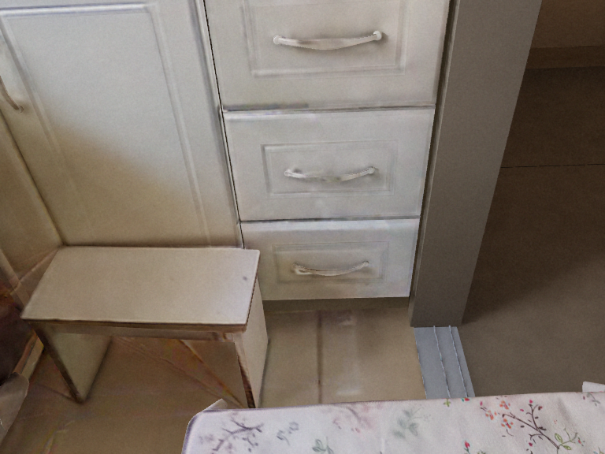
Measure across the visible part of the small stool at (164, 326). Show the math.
Real size ~ 39.4 cm
Endpoints: (30, 324), (266, 329)
Apparent size = sqrt((266 - 30)**2 + (329 - 324)**2) = 236 px
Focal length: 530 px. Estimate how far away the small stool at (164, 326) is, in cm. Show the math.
Depth = focal length * real size / apparent size = 530 * 39.4 / 236 = 88.5 cm
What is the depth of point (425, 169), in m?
0.848
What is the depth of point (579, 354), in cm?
104.5
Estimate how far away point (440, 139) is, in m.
0.803
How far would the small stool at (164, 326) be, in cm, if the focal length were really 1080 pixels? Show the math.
Depth = focal length * real size / apparent size = 1080 * 39.4 / 236 = 180.3 cm
